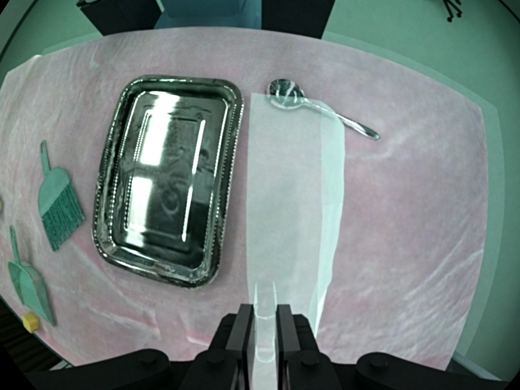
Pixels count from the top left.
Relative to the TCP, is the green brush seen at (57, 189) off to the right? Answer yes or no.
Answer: no
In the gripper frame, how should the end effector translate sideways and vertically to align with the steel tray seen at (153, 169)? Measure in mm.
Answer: 146 mm to the left, then 93 mm up
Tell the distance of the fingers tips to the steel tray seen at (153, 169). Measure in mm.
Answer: 237 mm
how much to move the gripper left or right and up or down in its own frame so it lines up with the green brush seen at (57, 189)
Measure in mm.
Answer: 346 mm to the left, then 62 mm up
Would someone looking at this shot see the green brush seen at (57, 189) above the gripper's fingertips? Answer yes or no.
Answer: yes
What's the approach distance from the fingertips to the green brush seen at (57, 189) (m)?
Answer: 0.149 m
